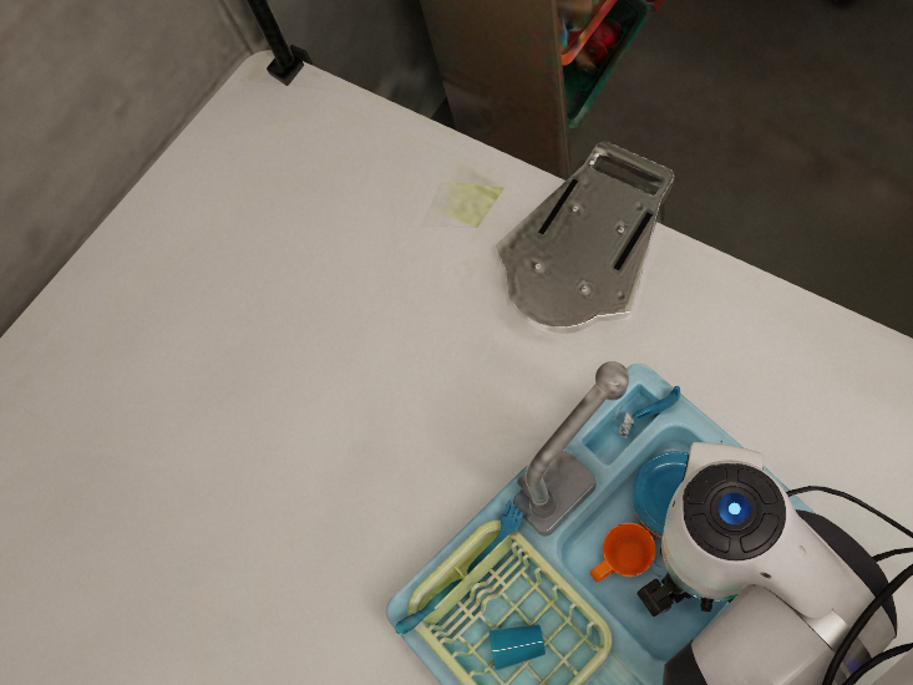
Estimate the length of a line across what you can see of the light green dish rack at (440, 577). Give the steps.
Physical size ~ 14.1 cm
Edge pixels: (458, 678), (562, 576)
Size in the image = sqrt((562 - 458)**2 + (678 - 576)**2) = 146 px
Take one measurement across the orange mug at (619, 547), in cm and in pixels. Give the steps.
Physical size ~ 5.5 cm
Edge pixels: (616, 525), (625, 576)
Size in the image = sqrt((625 - 616)**2 + (576 - 525)**2) = 52 px
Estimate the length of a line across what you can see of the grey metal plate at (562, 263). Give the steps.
Physical size ~ 17.1 cm
Edge pixels: (524, 219), (646, 260)
Size in the image = sqrt((646 - 524)**2 + (260 - 219)**2) = 129 px
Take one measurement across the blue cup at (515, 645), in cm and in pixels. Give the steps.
Physical size ~ 5.4 cm
Edge pixels: (492, 650), (544, 641)
Size in the image = sqrt((544 - 492)**2 + (650 - 641)**2) = 53 px
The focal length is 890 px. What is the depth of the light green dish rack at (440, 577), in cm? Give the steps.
Distance = focal length * physical size / size in the image = 890 * 14.1 / 146 = 86.0 cm
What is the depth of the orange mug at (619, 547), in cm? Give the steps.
Distance = focal length * physical size / size in the image = 890 * 5.5 / 52 = 94.1 cm
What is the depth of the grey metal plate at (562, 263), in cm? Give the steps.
Distance = focal length * physical size / size in the image = 890 * 17.1 / 129 = 118.0 cm
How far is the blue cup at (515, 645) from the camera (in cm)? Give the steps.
Distance = focal length * physical size / size in the image = 890 * 5.4 / 53 = 90.7 cm
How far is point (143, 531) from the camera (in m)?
1.071
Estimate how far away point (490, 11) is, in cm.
158.9
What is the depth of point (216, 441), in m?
1.111
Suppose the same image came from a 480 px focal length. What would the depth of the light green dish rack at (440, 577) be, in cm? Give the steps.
Distance = focal length * physical size / size in the image = 480 * 14.1 / 146 = 46.4 cm
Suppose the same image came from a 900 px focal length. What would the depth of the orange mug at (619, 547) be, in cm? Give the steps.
Distance = focal length * physical size / size in the image = 900 * 5.5 / 52 = 95.2 cm
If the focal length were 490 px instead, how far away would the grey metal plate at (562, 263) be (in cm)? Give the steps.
Distance = focal length * physical size / size in the image = 490 * 17.1 / 129 = 65.0 cm
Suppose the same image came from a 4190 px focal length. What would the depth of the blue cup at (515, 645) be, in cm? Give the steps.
Distance = focal length * physical size / size in the image = 4190 * 5.4 / 53 = 426.9 cm
